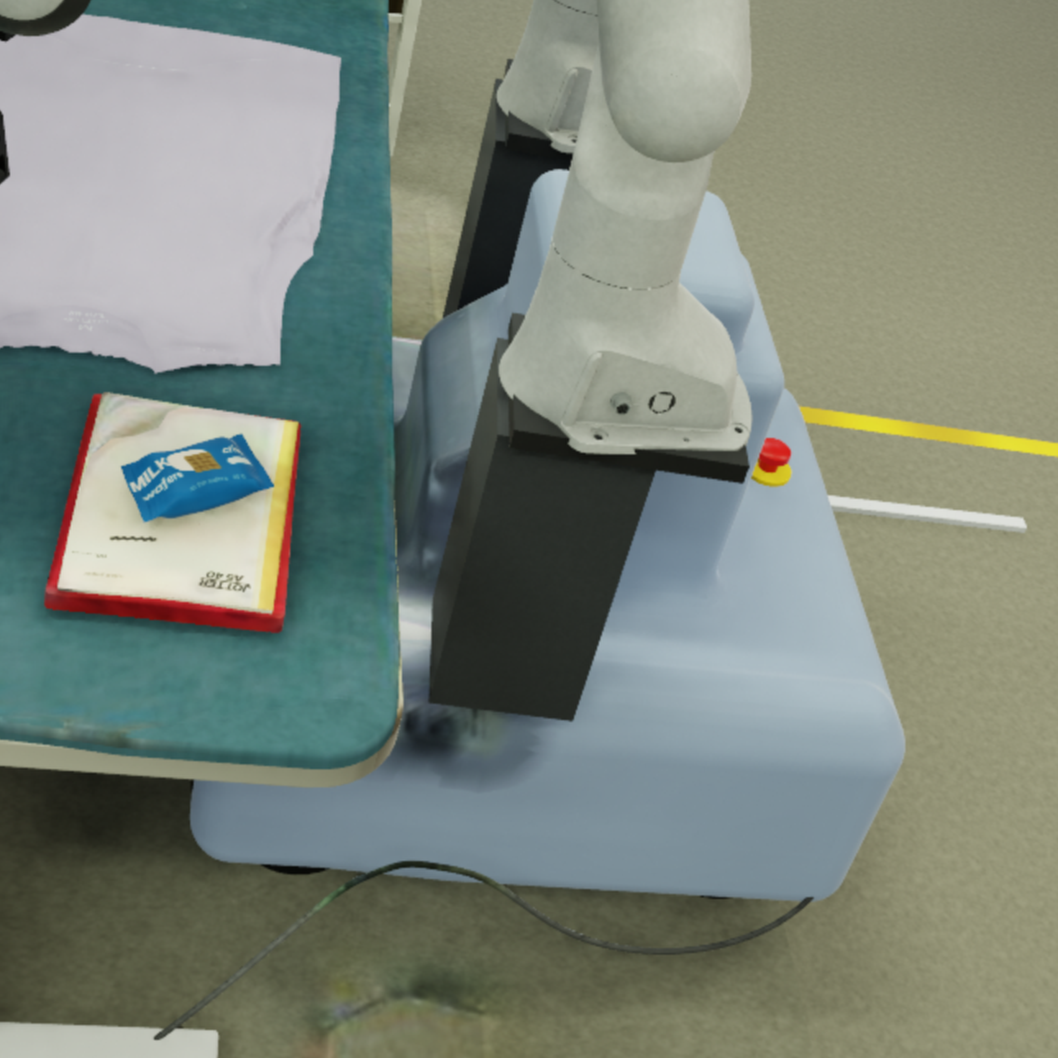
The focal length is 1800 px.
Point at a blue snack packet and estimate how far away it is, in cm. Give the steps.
Pixel: (153, 489)
Edges: (131, 493), (258, 461)
Size in the image = sqrt((258 - 131)**2 + (493 - 461)**2) = 131 px
Physical size ~ 10.0 cm
Depth = focal length * physical size / size in the image = 1800 * 10.0 / 131 = 137.4 cm
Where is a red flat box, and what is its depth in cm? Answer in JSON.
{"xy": [130, 607], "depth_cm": 123.7}
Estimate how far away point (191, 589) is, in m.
1.251
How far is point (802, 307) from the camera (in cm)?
312.4
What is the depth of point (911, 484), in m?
2.785
